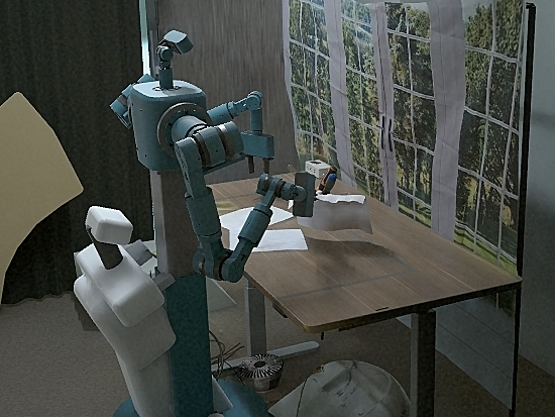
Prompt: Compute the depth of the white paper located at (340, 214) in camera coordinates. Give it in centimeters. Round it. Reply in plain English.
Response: The white paper located at (340, 214) lies at roughly 327cm from the camera.

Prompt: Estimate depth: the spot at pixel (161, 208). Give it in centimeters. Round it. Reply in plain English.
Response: From the viewpoint of this photo, the spot at pixel (161, 208) is 305cm away.

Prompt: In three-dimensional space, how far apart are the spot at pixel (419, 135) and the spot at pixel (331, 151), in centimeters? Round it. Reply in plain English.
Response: distance from the spot at pixel (419, 135) to the spot at pixel (331, 151) is roughly 74cm

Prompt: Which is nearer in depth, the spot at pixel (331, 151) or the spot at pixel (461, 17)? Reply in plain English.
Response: Looking at the spot at pixel (331, 151) and the spot at pixel (461, 17), the camera sits closer to the spot at pixel (461, 17).

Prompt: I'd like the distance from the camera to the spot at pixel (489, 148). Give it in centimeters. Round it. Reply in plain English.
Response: The spot at pixel (489, 148) lies at roughly 300cm from the camera.

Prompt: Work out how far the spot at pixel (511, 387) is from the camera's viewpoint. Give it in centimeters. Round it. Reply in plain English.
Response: From where the picture was taken, the spot at pixel (511, 387) is about 307cm away.

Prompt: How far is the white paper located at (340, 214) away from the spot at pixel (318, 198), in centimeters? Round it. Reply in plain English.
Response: Going straight from the white paper located at (340, 214) to the spot at pixel (318, 198) covers 13cm.

